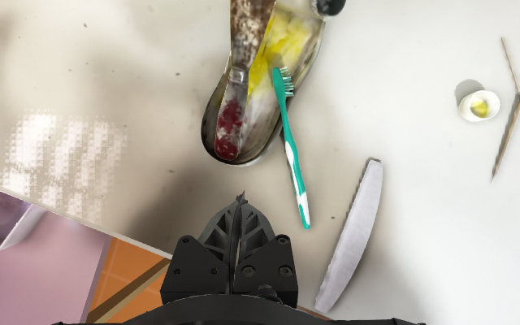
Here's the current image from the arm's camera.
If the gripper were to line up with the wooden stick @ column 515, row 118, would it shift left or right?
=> right
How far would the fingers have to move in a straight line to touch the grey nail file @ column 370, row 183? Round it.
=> 18cm
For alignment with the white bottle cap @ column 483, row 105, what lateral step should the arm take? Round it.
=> right by 26cm
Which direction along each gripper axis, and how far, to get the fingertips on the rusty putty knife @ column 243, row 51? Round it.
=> left by 0cm / up by 9cm / forward by 8cm
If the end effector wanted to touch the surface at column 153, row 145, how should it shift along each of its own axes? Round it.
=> left by 12cm / down by 2cm / forward by 16cm
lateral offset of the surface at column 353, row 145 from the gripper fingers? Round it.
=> right by 12cm
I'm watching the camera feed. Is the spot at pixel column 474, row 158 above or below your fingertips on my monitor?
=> above
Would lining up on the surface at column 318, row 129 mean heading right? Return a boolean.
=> true
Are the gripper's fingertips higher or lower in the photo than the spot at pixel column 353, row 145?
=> lower
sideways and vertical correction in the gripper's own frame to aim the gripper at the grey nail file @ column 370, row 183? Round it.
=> right by 14cm / down by 5cm
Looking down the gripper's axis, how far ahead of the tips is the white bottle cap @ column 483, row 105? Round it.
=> 13cm
